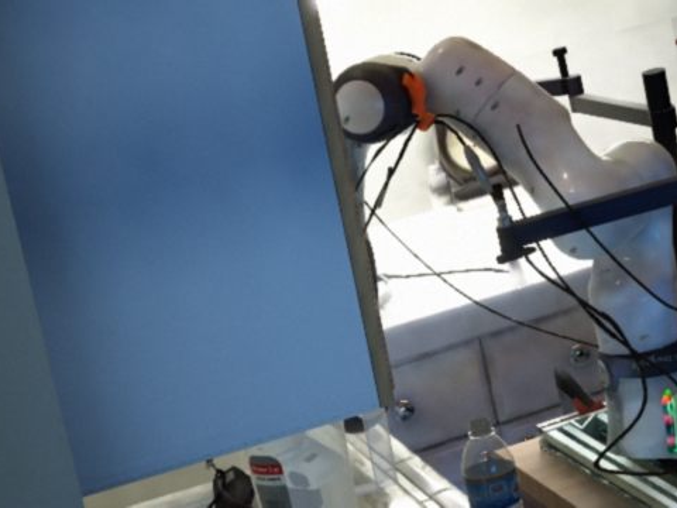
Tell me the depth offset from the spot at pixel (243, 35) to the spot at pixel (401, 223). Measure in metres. 2.59 m
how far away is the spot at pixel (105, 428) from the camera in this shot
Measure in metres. 2.55 m
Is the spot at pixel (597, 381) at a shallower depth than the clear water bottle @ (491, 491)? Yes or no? no
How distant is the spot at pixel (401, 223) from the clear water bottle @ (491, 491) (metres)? 1.76 m
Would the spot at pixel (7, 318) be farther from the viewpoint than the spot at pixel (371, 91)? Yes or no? no
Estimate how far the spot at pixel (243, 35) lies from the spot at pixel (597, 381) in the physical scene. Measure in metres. 2.21 m
